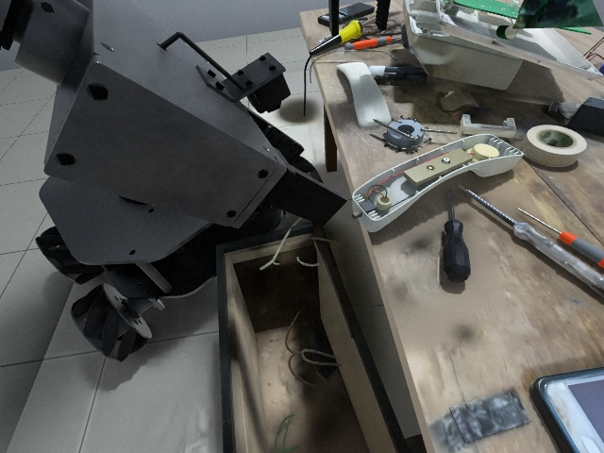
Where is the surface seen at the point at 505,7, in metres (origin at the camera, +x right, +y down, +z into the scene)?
(0.276, -0.297, 0.398)

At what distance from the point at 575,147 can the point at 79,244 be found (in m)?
0.82

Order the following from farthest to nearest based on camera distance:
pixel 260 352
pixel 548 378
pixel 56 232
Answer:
pixel 56 232 > pixel 260 352 > pixel 548 378

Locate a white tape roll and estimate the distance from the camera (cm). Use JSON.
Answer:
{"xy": [567, 151], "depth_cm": 34.0}

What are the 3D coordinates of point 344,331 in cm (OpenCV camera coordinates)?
(8.0, 19.7, 55.0)

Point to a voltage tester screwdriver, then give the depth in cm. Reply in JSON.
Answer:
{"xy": [555, 255], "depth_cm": 26.9}

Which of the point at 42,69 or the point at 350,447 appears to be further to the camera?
the point at 350,447

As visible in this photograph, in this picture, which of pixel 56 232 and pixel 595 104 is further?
pixel 56 232

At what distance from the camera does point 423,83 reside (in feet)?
1.61

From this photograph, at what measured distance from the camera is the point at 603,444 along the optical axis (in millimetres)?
184

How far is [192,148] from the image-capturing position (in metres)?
0.12

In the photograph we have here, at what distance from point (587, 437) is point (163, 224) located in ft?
2.14

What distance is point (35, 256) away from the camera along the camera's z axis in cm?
101.2

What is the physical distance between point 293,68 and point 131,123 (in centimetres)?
187.8

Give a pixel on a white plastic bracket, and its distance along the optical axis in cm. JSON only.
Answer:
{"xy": [494, 129], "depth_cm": 38.9}

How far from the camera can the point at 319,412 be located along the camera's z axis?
643 mm

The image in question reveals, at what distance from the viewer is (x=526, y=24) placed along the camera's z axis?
13.20 inches

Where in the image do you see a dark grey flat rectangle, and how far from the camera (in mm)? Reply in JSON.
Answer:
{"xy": [480, 424], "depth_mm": 204}

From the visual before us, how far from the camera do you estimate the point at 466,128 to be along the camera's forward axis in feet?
1.31

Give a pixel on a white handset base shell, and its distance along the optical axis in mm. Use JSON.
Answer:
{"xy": [434, 168], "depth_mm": 311}

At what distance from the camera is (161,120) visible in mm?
103

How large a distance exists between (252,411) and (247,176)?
493 mm
